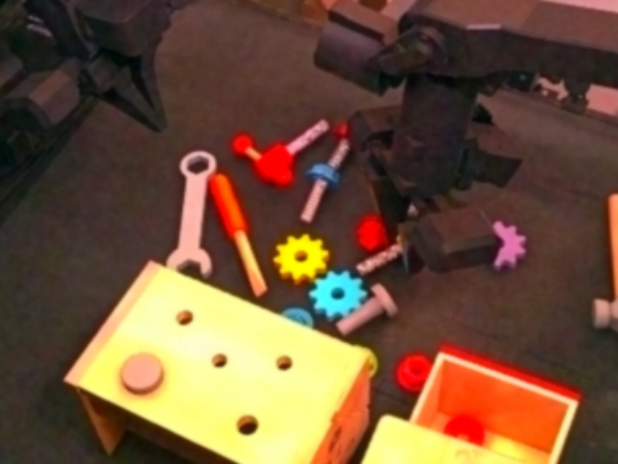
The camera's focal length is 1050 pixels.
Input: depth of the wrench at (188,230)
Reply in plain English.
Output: That's 1.054 meters.
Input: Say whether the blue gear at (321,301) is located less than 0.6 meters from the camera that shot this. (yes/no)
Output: No.
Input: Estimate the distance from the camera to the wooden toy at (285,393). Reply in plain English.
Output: 0.807 meters, roughly.
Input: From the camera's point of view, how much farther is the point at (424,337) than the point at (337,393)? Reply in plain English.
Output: My estimate is 0.173 meters.
